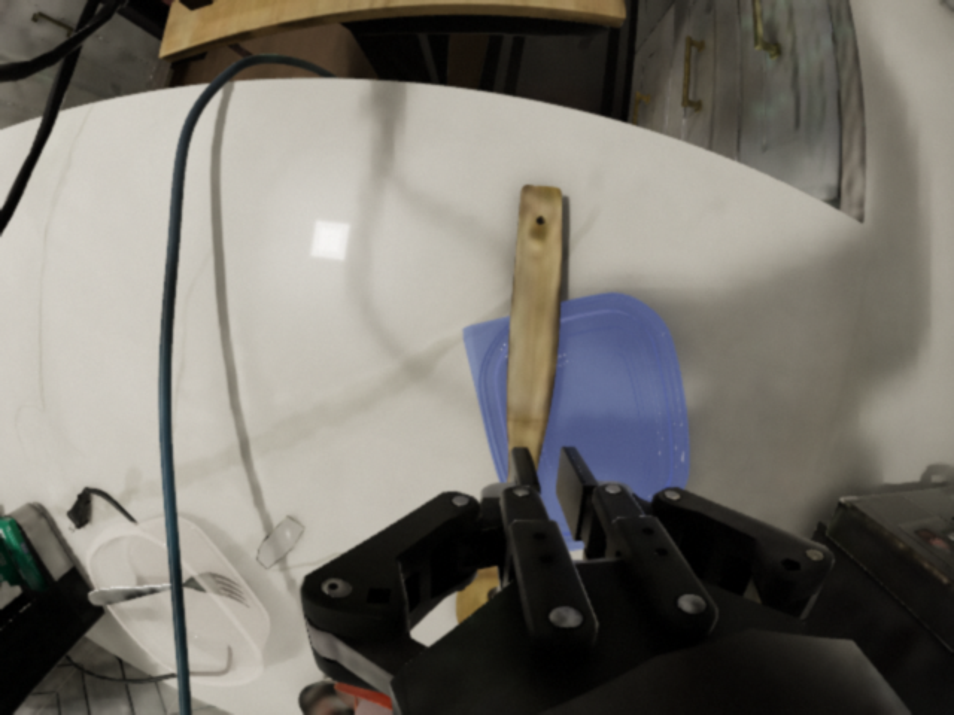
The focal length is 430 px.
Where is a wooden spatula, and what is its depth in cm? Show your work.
Position in the image: (534, 353)
Endpoints: (508, 332), (558, 336)
Span in the image = sqrt((558 - 508)^2 + (336 - 332)^2) = 50 px
Physical span: about 2.7 cm
Distance from the camera = focal length * physical span / span in the image = 430 * 2.7 / 50 = 23.2 cm
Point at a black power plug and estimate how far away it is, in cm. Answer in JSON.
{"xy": [79, 508], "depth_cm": 26.4}
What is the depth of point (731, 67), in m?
0.438
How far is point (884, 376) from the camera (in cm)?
24.6
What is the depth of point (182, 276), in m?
0.237
